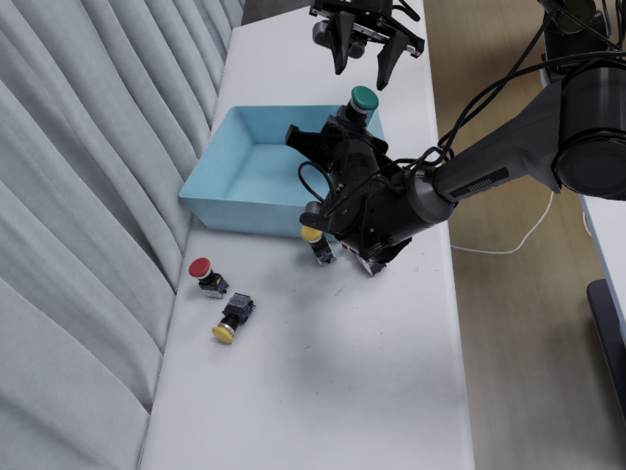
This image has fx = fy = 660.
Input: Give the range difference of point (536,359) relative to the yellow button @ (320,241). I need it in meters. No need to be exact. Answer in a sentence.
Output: Point (536,359) sits deeper in the scene than the yellow button @ (320,241), by 0.6 m.
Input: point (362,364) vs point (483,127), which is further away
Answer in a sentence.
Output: For point (362,364) versus point (483,127), the deeper object is point (483,127).
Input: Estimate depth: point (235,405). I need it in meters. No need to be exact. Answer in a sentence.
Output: Point (235,405) sits 1.0 m from the camera.
